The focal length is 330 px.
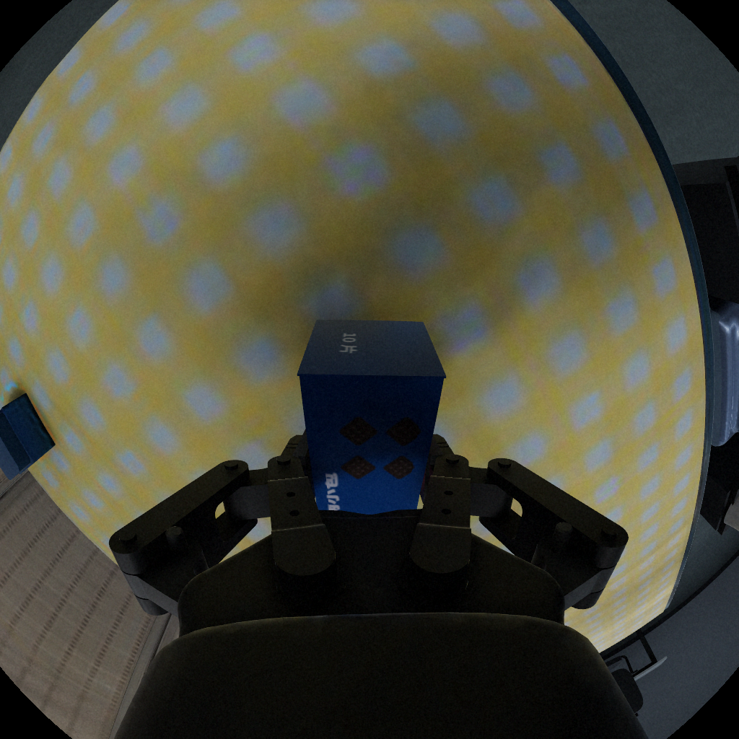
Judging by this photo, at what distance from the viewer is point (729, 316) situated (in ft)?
0.761

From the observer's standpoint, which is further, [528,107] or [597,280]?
[597,280]

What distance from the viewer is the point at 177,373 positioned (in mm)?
197

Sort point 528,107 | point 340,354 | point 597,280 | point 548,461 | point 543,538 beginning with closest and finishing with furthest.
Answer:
point 543,538, point 340,354, point 528,107, point 597,280, point 548,461

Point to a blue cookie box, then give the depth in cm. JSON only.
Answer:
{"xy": [350, 373], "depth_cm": 9.9}

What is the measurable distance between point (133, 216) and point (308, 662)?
24.0 cm

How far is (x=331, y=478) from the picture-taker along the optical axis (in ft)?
0.400

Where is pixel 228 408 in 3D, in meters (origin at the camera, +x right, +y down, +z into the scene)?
(-0.095, 0.027, 0.206)

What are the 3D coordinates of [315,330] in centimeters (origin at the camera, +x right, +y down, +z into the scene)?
(-2.2, -1.5, 12.7)

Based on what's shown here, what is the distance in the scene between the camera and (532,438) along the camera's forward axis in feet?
0.713

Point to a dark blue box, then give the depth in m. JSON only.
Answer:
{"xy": [22, 447], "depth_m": 0.181}

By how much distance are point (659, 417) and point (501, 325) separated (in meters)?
0.204

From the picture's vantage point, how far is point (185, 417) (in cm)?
20.9

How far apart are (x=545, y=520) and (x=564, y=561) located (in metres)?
0.015

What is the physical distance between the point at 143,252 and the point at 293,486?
185 mm

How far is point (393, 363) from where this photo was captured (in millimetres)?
106

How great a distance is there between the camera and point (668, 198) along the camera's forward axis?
0.493 feet

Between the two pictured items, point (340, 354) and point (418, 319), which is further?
point (418, 319)

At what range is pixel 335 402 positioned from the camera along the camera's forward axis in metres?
0.104
